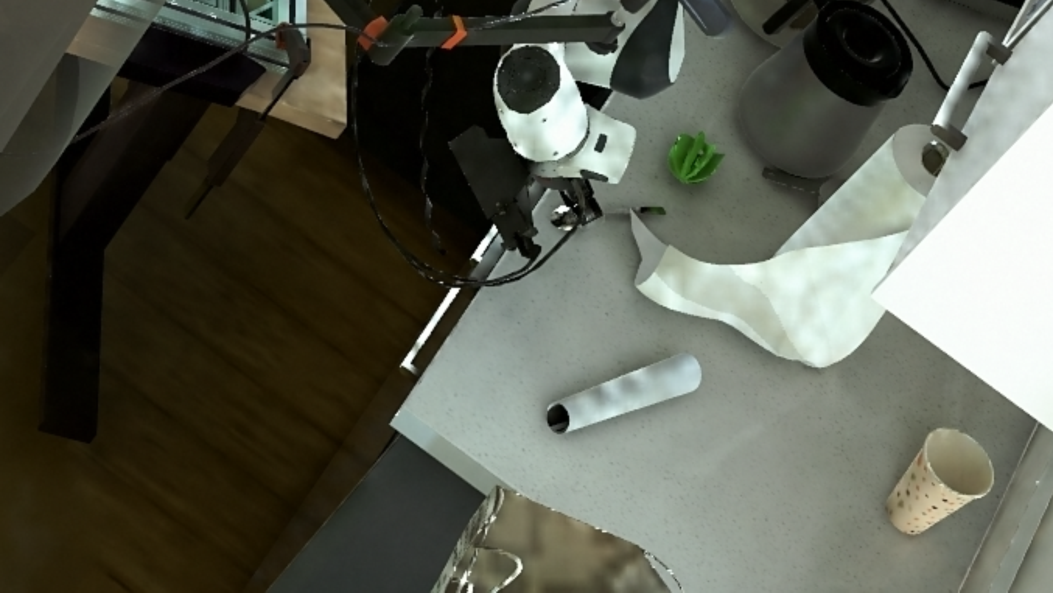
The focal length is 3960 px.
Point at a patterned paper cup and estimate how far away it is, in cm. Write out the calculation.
Position in the image: (966, 470)
Endpoints: (914, 533), (973, 439)
Size in the image = √((973 − 914)² + (533 − 439)²) = 111 px
True size ≈ 12.6 cm
Depth = focal length × true size ÷ size in the image = 3960 × 12.6 ÷ 111 = 449.5 cm
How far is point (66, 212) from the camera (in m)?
5.227
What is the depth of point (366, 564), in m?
4.378
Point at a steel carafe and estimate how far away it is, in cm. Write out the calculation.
Position in the image: (789, 117)
Endpoints: (760, 152), (871, 6)
Size in the image = √((871 − 760)² + (152 − 6)²) = 183 px
True size ≈ 21.6 cm
Depth = focal length × true size ÷ size in the image = 3960 × 21.6 ÷ 183 = 467.4 cm
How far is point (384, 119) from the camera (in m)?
5.527
